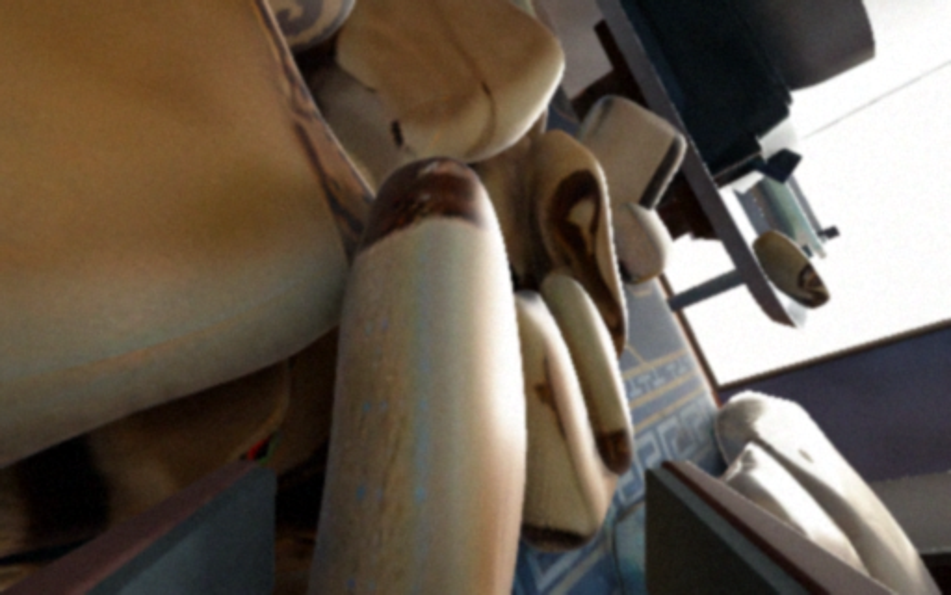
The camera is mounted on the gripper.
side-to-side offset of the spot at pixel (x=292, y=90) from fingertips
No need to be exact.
left by 4 centimetres
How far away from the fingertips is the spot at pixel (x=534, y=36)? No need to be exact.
about 23 centimetres
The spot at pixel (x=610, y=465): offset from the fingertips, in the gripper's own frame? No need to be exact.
right by 6 centimetres, down by 4 centimetres and forward by 14 centimetres
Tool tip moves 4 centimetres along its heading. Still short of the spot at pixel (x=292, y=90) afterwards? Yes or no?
no
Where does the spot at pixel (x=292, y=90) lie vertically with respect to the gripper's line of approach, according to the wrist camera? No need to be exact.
up by 8 centimetres
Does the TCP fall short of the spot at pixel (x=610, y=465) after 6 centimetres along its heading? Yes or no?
yes
